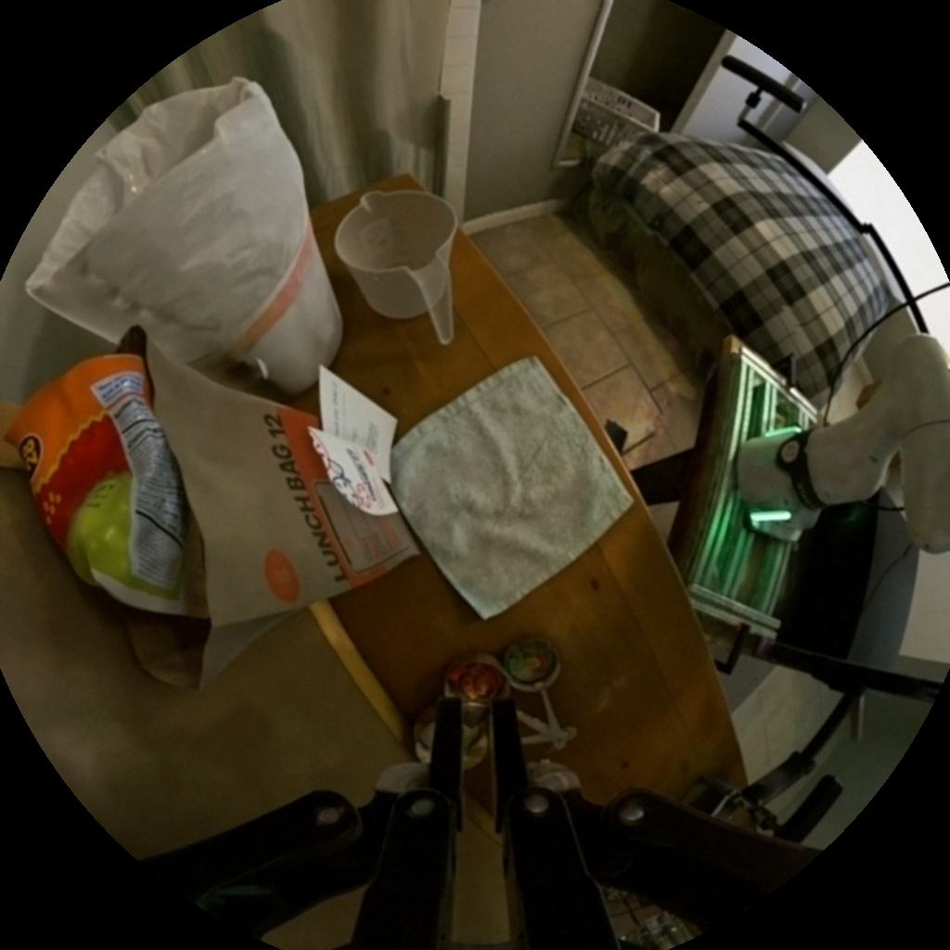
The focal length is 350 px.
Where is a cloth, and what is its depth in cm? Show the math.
Pixel: (504, 461)
Opposite edges: (448, 403), (562, 568)
Size in the image = sqrt((562 - 448)**2 + (568 - 403)**2) = 201 px
Actual size ~ 22.8 cm
Depth = focal length * actual size / size in the image = 350 * 22.8 / 201 = 39.7 cm
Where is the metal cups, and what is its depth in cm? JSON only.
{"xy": [526, 678], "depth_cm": 35.6}
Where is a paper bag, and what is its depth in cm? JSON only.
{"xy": [284, 524], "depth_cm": 16.5}
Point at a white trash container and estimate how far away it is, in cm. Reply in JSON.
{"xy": [198, 211], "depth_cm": 10.2}
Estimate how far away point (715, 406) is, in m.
0.572
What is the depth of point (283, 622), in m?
0.265
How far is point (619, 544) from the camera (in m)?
0.392
